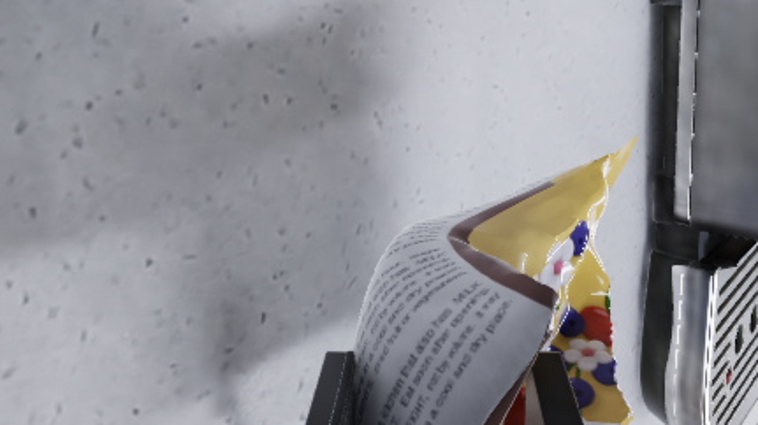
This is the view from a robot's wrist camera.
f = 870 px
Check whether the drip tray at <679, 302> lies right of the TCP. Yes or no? Yes
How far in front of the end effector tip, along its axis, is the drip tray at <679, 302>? About 11.8 in
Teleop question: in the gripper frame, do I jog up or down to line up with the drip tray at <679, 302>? Down
